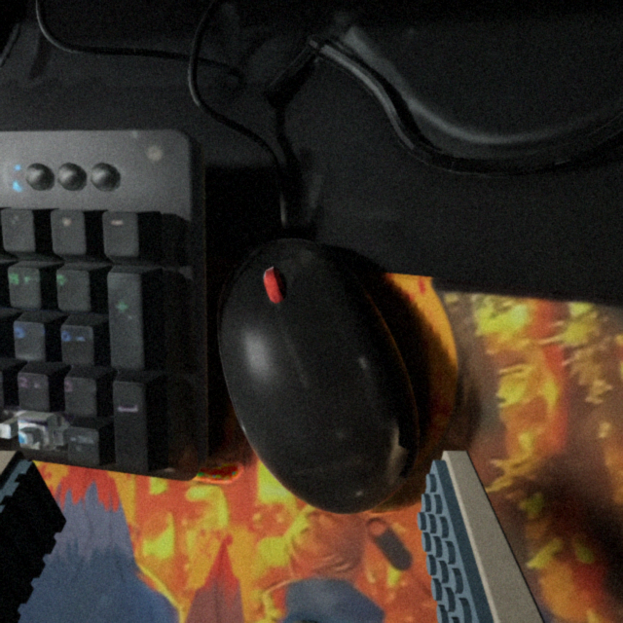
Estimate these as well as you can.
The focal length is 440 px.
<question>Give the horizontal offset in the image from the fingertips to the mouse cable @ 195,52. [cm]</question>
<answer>left by 2.8 centimetres</answer>
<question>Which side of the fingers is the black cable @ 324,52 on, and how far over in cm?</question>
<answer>right by 1.9 centimetres</answer>
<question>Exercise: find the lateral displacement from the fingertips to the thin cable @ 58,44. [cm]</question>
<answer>left by 7.2 centimetres</answer>
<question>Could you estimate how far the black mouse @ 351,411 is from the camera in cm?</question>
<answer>14.2 centimetres</answer>
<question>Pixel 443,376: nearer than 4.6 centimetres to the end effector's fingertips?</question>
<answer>no</answer>
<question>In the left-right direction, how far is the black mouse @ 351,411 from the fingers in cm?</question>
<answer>right by 2.7 centimetres</answer>
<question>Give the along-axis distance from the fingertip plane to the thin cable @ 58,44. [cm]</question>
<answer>11.6 centimetres</answer>
